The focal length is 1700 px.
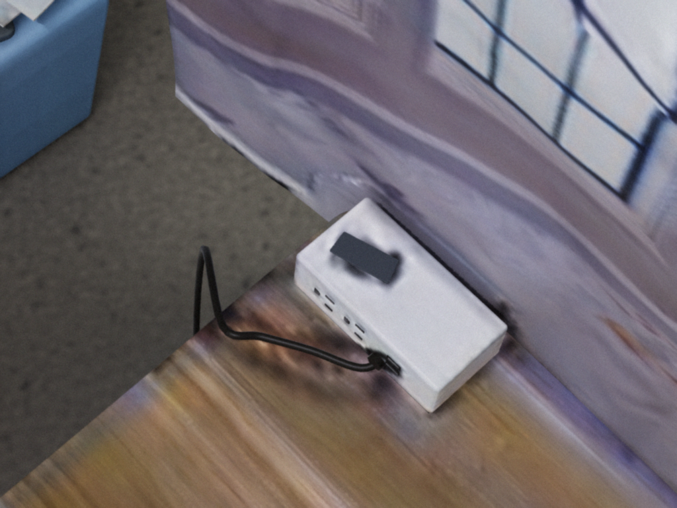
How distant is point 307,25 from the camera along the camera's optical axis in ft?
3.595

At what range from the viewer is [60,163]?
2.241 metres

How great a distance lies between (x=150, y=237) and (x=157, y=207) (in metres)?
0.045

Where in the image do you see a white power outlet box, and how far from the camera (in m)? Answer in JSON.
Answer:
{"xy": [434, 315], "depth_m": 1.165}

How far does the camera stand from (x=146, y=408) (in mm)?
1173

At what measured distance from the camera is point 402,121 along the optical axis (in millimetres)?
1102

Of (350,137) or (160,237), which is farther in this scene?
(160,237)

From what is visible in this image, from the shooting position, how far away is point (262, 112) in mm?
1232

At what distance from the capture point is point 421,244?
1225 mm

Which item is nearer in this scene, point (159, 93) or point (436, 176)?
point (436, 176)

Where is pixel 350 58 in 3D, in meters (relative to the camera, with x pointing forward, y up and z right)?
(1.097, 0.126, 0.007)

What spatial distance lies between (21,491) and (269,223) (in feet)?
3.618

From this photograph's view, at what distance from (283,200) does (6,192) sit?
1.186ft

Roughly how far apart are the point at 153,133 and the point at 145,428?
3.750ft

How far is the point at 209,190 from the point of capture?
88.04 inches

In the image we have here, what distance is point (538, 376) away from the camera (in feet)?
3.937

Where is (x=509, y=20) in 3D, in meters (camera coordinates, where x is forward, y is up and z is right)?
(0.877, 0.120, 0.088)

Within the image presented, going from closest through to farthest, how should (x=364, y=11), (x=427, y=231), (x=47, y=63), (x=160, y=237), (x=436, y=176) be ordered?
1. (x=364, y=11)
2. (x=436, y=176)
3. (x=427, y=231)
4. (x=47, y=63)
5. (x=160, y=237)
